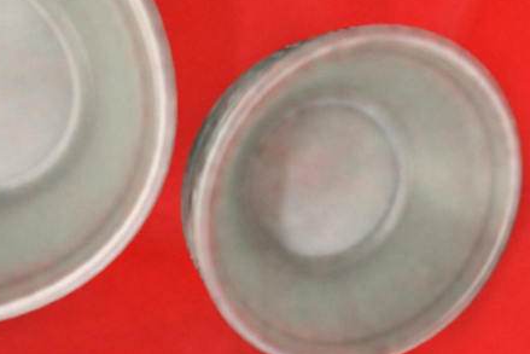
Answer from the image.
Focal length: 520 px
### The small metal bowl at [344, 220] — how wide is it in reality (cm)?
Close to 14.4 centimetres.

